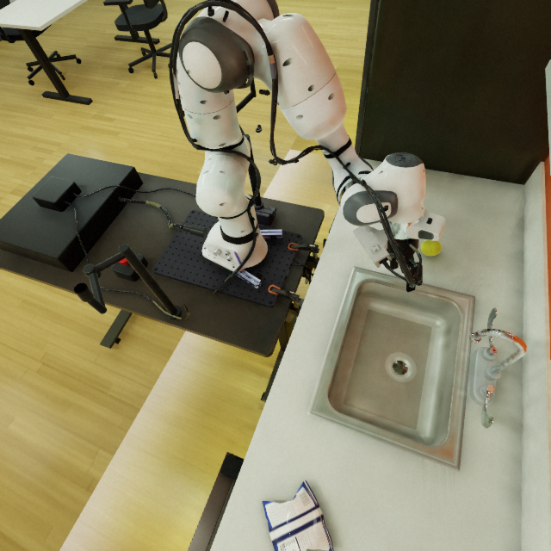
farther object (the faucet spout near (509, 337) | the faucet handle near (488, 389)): faucet handle
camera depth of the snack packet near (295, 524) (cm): 69.8
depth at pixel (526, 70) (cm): 93.5
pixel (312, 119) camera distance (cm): 56.8
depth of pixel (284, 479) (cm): 79.7
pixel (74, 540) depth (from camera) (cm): 149.1
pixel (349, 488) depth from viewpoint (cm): 77.6
